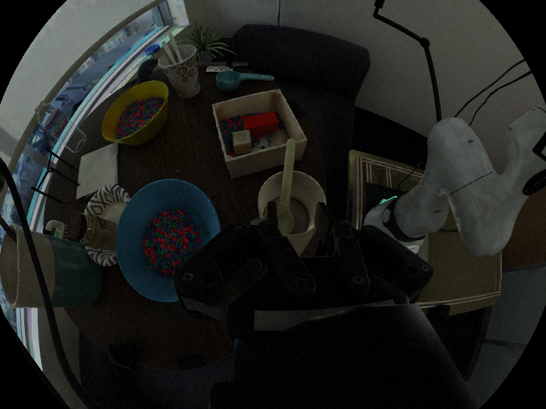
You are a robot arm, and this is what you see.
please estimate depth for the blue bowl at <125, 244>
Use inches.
about 9.8 in
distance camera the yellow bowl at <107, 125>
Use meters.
about 0.318 m
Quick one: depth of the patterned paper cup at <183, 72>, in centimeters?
about 32.3 cm
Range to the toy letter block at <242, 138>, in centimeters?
about 32.3 cm
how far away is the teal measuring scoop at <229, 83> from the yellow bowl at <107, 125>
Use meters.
about 0.297 m
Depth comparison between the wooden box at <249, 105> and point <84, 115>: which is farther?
point <84, 115>
